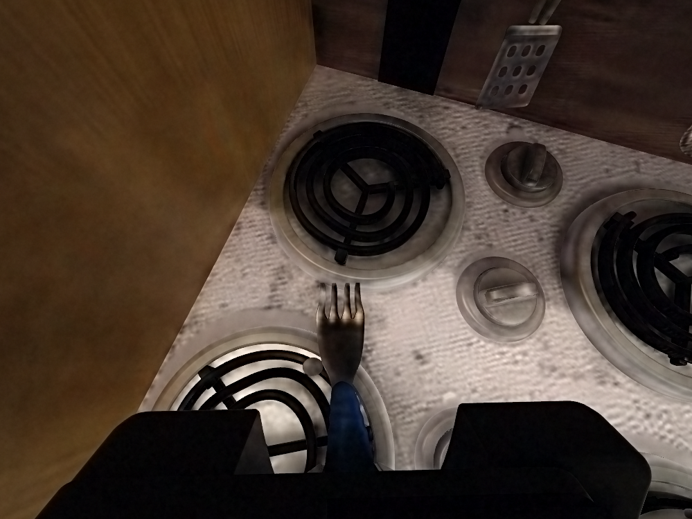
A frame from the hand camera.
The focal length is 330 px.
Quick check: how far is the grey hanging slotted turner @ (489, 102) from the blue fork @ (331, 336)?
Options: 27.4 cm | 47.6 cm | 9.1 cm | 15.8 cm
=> 15.8 cm
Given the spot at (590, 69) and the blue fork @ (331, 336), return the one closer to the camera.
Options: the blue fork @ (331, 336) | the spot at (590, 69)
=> the blue fork @ (331, 336)
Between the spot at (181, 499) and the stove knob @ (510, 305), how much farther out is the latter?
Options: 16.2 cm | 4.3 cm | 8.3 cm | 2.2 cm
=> 16.2 cm
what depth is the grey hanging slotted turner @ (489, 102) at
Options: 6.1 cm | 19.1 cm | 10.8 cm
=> 19.1 cm
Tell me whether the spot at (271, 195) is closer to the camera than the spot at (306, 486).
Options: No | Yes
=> No
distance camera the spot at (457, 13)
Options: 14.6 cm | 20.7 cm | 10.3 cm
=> 20.7 cm
